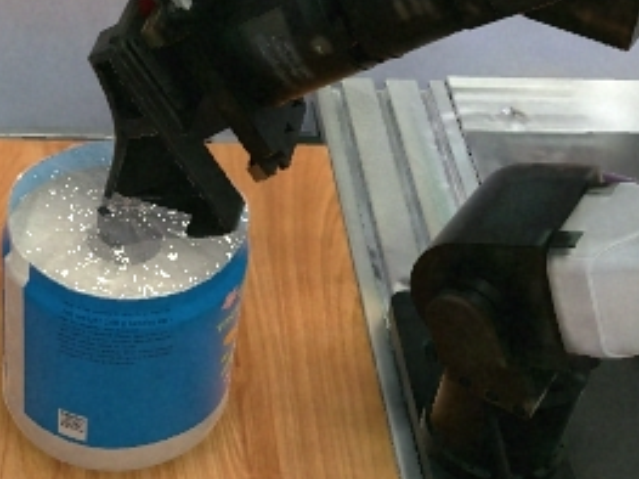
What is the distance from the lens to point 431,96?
2.891ft

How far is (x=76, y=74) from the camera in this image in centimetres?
83.9

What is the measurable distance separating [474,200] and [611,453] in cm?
16.2

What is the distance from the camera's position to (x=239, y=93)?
53.2cm

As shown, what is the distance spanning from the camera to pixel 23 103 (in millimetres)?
849

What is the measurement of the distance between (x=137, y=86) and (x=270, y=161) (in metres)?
0.07

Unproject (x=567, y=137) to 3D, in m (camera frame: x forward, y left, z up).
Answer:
(0.848, -0.158, 0.065)

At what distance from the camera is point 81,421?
576 mm

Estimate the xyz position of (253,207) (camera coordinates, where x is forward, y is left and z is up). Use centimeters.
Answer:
(76.2, 3.9, 1.9)

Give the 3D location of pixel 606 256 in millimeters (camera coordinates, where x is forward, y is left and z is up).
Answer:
(514, -111, -7)

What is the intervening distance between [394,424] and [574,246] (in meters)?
0.17

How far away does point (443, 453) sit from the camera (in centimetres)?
61.3

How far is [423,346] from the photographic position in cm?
68.2

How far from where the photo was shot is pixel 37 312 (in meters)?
0.54

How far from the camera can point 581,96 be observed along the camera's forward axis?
885mm
